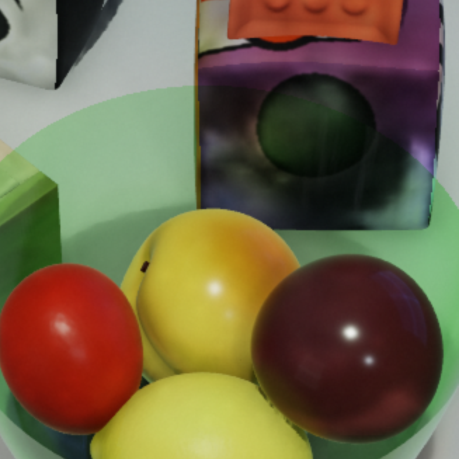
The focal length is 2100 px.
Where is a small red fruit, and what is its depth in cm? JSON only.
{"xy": [47, 327], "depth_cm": 60.2}
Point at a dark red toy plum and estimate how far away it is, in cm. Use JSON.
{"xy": [344, 371], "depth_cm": 57.7}
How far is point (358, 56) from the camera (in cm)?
65.5
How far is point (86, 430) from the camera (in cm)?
61.4
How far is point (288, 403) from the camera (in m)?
0.59
